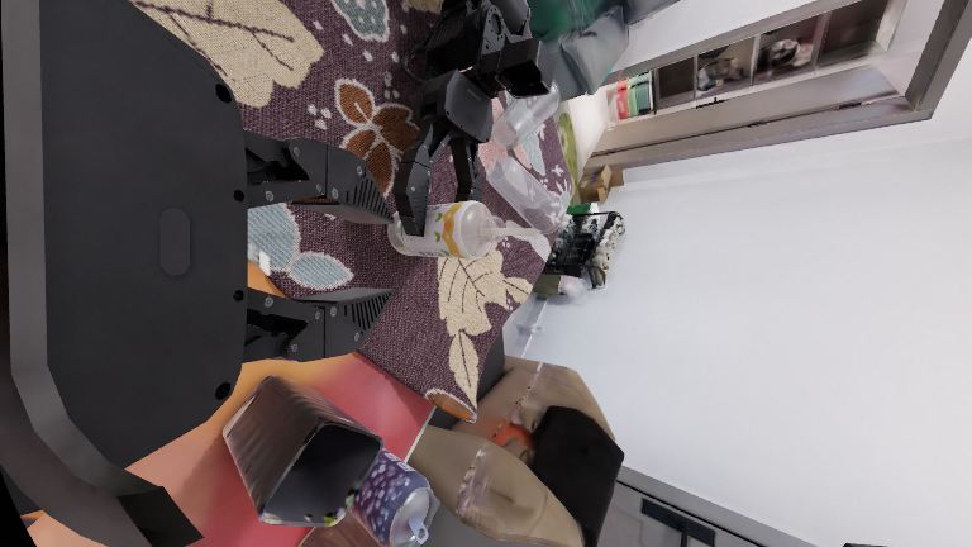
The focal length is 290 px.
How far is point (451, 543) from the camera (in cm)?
138.6
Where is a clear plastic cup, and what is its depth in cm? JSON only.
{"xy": [523, 184], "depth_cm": 51.8}
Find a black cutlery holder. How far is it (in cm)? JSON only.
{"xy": [299, 452], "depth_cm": 19.2}
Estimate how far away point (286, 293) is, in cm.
28.1
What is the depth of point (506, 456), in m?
0.689
